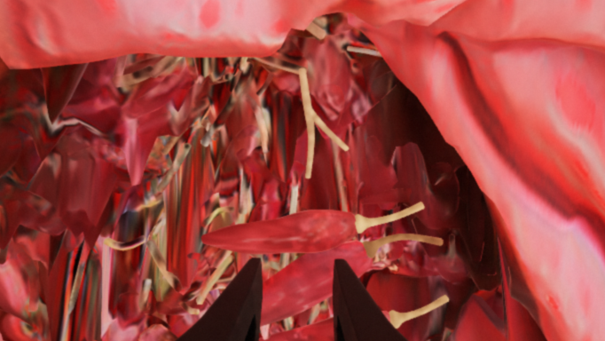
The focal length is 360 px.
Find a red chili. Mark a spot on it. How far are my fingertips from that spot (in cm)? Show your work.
Where the fingertips would meet: pixel (297, 274), depth ≈ 10.7 cm
Red chili: pixel (271, 234), depth ≈ 19.2 cm
Ahead = object depth - fingertip depth = 19.2 - 10.7 = 8.5 cm
Right of the fingertips ≈ -1.7 cm
Down from the fingertips ≈ 0.8 cm
Straight-line distance = √(ahead² + right² + down²) = √(8.5² + (-1.7)² + 0.8²) = 8.7 cm
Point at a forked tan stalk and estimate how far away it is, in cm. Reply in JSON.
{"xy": [308, 113], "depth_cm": 18.9}
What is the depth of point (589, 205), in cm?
14.3
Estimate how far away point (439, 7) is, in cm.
12.0
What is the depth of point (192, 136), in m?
0.240
